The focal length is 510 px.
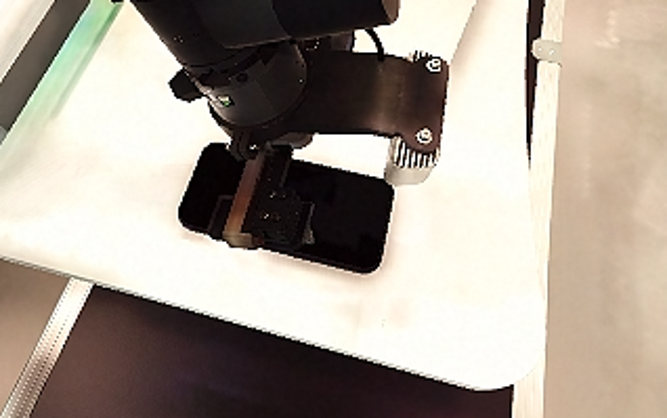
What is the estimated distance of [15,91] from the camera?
2.078 ft

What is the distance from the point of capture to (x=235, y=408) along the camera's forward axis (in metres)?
0.531

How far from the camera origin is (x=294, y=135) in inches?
10.94

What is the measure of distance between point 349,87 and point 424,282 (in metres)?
0.189

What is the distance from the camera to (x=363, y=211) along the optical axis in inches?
16.24

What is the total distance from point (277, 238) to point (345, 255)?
0.128 meters

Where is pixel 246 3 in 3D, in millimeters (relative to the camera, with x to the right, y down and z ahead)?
(-34, -80, 192)

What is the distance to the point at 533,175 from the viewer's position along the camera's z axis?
2.146 ft

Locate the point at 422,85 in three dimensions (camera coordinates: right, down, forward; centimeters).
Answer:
(4.6, -6.6, 26.9)

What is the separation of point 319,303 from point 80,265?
18.8cm

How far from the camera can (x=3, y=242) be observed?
1.298 ft

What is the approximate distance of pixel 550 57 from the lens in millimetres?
729

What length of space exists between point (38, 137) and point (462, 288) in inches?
14.93

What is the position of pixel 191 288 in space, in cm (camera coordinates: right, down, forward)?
(-10.8, 5.9, 39.1)

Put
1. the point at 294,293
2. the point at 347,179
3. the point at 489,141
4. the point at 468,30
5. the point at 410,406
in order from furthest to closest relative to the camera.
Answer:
the point at 410,406
the point at 468,30
the point at 489,141
the point at 347,179
the point at 294,293

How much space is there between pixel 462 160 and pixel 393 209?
3.03 inches

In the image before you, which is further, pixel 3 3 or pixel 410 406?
pixel 410 406

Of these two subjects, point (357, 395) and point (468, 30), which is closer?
point (468, 30)

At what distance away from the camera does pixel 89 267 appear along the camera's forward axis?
0.392 metres

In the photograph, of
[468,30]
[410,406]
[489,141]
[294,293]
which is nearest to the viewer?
[294,293]

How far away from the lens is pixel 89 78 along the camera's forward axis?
46.2 centimetres

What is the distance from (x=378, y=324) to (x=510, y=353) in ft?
0.308

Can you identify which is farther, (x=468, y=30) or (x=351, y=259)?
(x=468, y=30)
